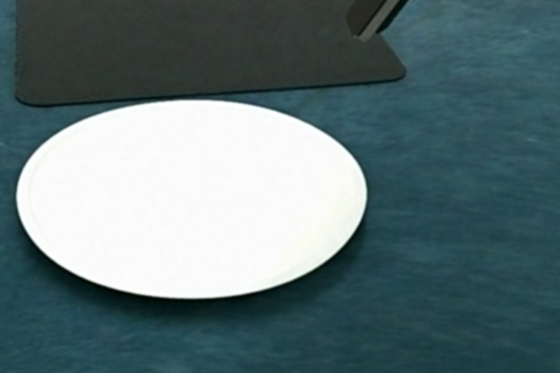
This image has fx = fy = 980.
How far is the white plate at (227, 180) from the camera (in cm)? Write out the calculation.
Physical span ≈ 20.6 cm
Opposite edges: (17, 199), (365, 199)
Span in pixels = 365 - 17 = 348 px
Distance from the camera = focal length · physical span / span in pixels = 980 · 20.6 / 348 = 58.0 cm
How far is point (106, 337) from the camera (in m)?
0.508
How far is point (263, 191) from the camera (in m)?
0.620
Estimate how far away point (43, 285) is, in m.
0.542
